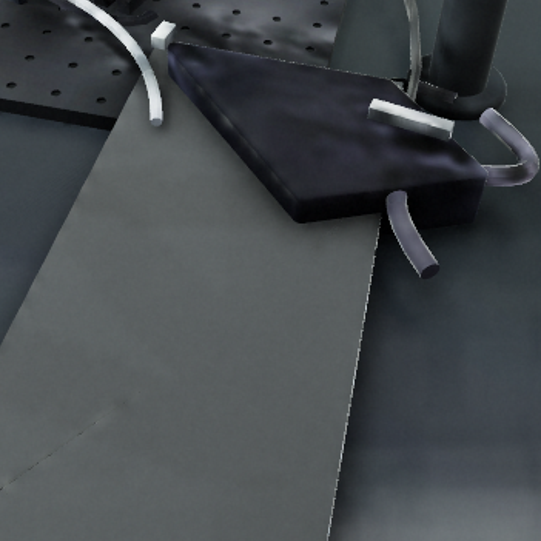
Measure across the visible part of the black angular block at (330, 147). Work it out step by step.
Actual size: about 13.9 cm
Edge pixels: (215, 128), (486, 175)
Apparent size = sqrt((486 - 215)^2 + (175 - 128)^2) = 275 px
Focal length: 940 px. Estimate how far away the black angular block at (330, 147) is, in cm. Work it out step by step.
Distance from the camera = focal length * actual size / apparent size = 940 * 13.9 / 275 = 47.5 cm
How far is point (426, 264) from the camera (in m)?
0.415
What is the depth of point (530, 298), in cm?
44.8
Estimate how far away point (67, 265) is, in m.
0.418
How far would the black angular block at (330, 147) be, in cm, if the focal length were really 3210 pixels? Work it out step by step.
Distance from the camera = focal length * actual size / apparent size = 3210 * 13.9 / 275 = 162.3 cm
